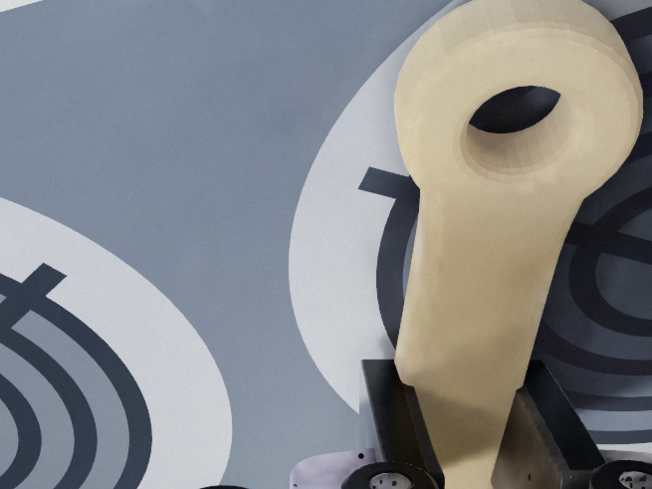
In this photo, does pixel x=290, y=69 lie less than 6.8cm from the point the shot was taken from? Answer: No
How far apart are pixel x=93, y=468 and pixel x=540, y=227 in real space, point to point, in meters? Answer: 0.097m
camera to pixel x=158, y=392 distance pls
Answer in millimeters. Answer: 177mm
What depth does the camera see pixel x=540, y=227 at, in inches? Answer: 5.3in
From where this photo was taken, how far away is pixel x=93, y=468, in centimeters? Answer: 19.1cm
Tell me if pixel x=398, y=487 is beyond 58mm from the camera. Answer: Yes
